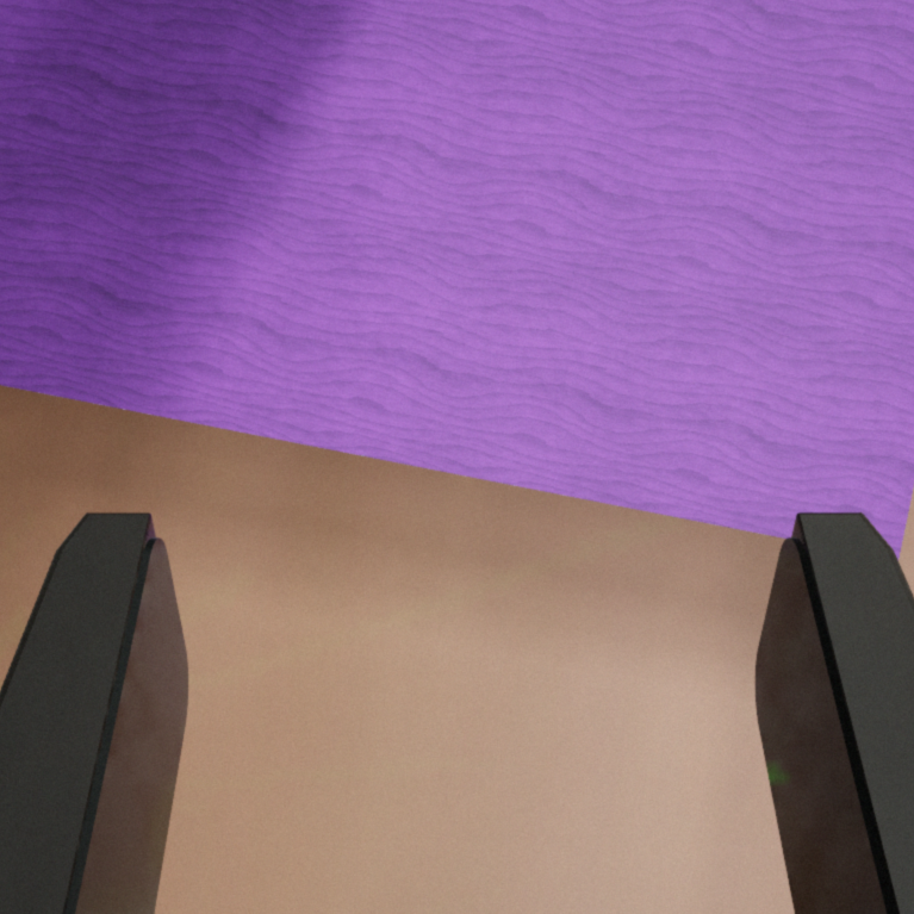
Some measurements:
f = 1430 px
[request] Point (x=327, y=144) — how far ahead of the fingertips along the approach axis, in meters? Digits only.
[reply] 0.402
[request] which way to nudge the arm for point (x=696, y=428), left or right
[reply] right
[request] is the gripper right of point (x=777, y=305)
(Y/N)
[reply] N
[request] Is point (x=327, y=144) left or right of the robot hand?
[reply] left
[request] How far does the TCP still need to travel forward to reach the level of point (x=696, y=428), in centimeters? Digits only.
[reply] 32.7
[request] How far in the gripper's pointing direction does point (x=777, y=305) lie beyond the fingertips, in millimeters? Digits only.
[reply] 358
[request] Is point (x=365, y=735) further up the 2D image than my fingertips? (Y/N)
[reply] N
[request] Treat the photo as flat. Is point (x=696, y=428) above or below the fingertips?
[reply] above
